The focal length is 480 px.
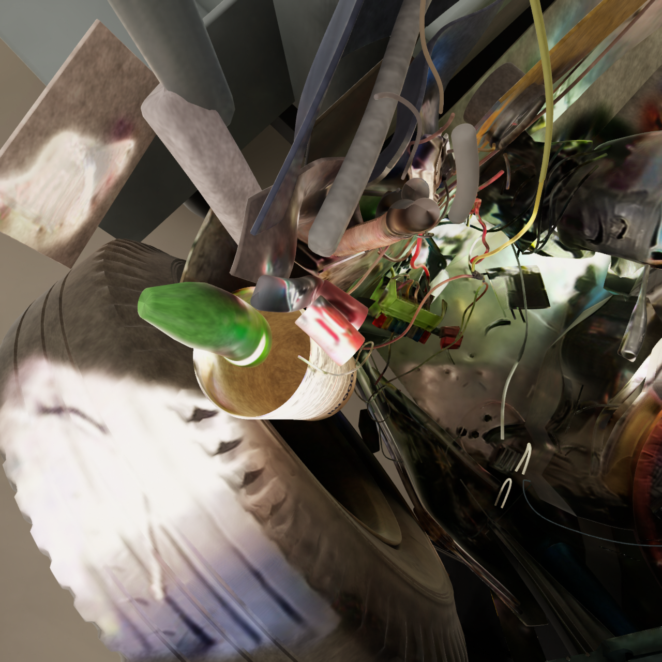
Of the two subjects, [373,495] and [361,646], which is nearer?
[361,646]

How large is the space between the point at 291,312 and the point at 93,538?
0.227 meters

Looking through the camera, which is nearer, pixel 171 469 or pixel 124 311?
pixel 171 469

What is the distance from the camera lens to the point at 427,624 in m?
0.473

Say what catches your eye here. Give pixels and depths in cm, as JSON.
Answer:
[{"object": "thin whitish-grey wire", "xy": [502, 417], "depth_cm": 55.8}]

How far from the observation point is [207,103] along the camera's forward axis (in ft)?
0.832

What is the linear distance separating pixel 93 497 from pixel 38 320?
8.20 inches

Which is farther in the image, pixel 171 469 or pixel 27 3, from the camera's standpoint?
pixel 27 3

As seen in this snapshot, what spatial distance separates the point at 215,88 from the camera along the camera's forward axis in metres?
0.248

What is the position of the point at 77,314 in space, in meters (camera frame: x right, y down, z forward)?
(-0.236, -0.016, 0.452)

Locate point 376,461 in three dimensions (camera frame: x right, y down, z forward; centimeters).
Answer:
(8.8, 25.4, 94.2)

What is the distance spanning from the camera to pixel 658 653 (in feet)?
1.112

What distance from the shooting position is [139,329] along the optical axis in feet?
1.403

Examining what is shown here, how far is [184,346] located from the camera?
1.467 ft

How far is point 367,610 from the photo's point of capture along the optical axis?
1.307 ft

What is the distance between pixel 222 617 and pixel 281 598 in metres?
0.045

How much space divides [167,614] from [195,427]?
0.444 feet

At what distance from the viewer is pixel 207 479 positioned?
36.4cm
